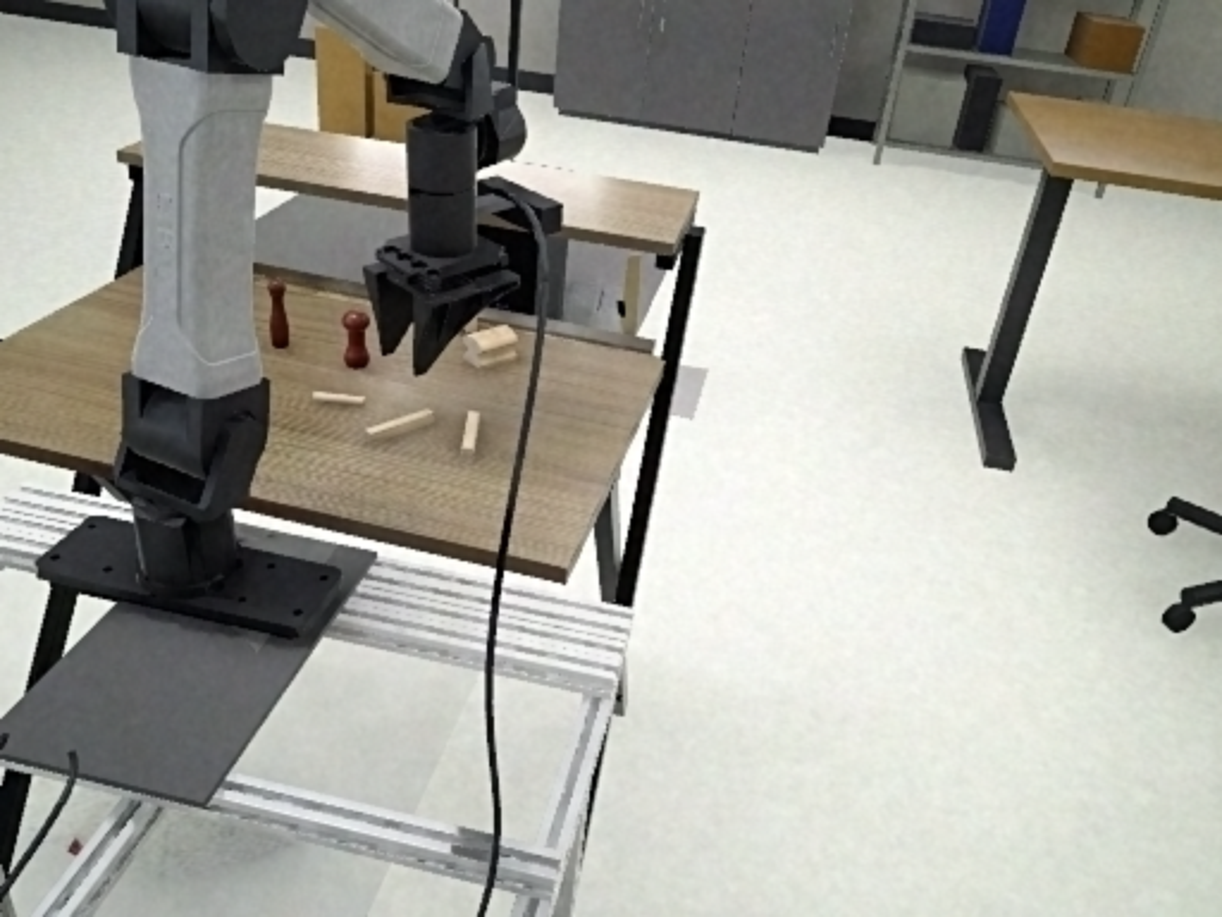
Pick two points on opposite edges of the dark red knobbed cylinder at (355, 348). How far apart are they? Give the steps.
Physical size: about 6.1 cm
Edges: (355, 310), (355, 370)
Apparent size = 370 - 310 = 60 px
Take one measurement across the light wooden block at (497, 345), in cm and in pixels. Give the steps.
Physical size: about 5.8 cm
Edges: (463, 354), (517, 341)
Apparent size = sqrt((517 - 463)^2 + (354 - 341)^2) = 56 px
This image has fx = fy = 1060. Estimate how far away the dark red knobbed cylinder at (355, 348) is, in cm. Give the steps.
Depth = focal length * physical size / apparent size = 1060 * 6.1 / 60 = 107.8 cm
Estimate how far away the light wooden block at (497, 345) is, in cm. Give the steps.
Depth = focal length * physical size / apparent size = 1060 * 5.8 / 56 = 109.8 cm
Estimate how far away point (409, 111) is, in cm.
245.1
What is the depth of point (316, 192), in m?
1.133
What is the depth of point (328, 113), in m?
2.493
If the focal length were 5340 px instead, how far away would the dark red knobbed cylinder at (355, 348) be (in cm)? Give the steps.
Depth = focal length * physical size / apparent size = 5340 * 6.1 / 60 = 542.9 cm
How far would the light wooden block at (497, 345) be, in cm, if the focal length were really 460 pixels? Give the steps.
Depth = focal length * physical size / apparent size = 460 * 5.8 / 56 = 47.6 cm
